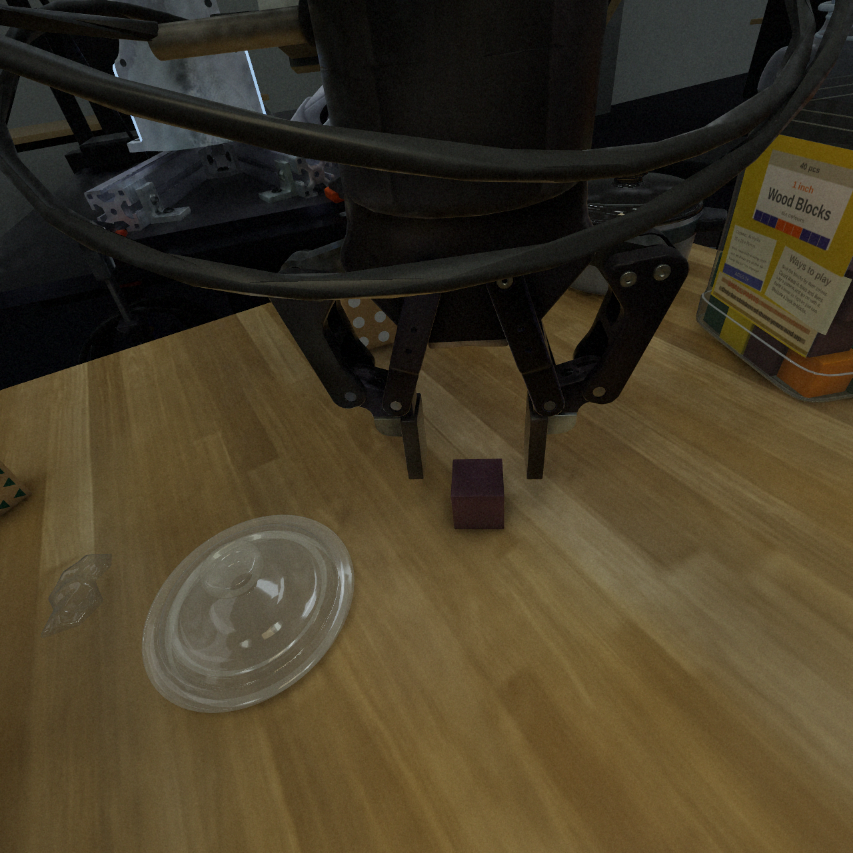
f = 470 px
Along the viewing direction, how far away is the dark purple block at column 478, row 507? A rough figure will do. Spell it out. twenty-three centimetres
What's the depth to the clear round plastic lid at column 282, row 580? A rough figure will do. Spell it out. twenty-one centimetres
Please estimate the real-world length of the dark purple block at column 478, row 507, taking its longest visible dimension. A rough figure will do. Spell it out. four centimetres
